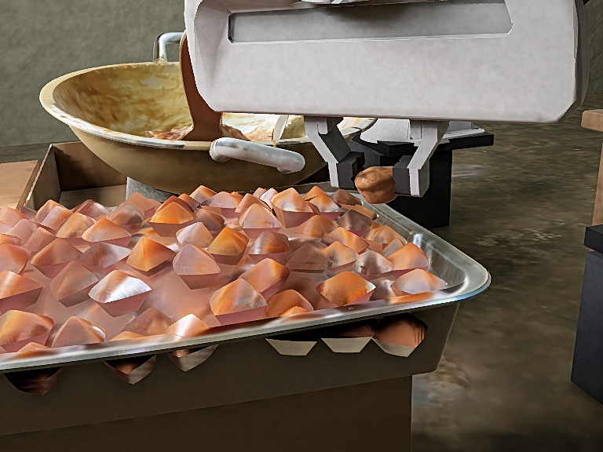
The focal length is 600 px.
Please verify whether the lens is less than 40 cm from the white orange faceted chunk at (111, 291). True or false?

true

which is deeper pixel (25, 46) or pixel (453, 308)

pixel (25, 46)

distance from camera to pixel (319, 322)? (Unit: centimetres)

approximately 27.0 cm

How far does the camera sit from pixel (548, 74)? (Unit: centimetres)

approximately 25.0 cm

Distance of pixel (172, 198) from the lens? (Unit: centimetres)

approximately 42.0 cm

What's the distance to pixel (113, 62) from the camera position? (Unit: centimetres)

approximately 206.4 cm

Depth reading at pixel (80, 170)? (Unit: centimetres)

approximately 86.6 cm

